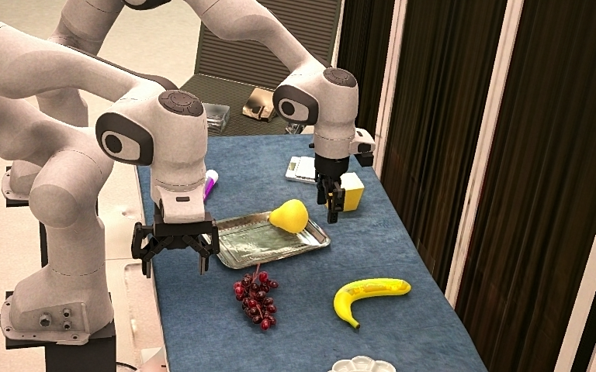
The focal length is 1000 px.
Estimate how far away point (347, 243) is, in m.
2.351
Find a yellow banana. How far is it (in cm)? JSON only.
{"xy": [341, 303], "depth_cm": 211.1}
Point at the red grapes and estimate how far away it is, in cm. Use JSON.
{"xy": [253, 291], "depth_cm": 212.8}
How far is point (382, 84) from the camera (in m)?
2.845
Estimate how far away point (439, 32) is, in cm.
253.4
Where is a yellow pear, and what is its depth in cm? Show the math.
Position in the image: (288, 218)
Endpoints: (277, 208), (307, 223)
Size in the image = √((307 - 277)² + (223 - 208)²) = 34 px
Physical size ≈ 7.7 cm
Distance from the camera = focal length · physical size / size in the image = 1000 · 7.7 / 34 = 226.5 cm
